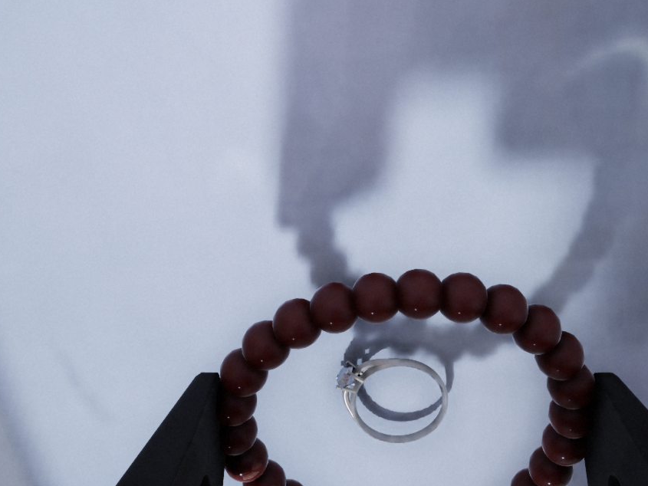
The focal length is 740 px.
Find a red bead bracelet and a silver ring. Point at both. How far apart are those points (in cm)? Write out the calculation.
Red bead bracelet: at (461, 293), depth ≈ 10.4 cm
Silver ring: at (377, 364), depth ≈ 14.7 cm
Offset in the image plane ≈ 2.2 cm
Depth offset = 14.7 − 10.4 = 4.3 cm
Straight-line distance = √(offset in the image plane² + depth offset²) = √(2.2² + 4.3²) = 4.8 cm
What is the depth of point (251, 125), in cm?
13.3
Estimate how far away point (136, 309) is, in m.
0.15
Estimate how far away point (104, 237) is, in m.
0.14
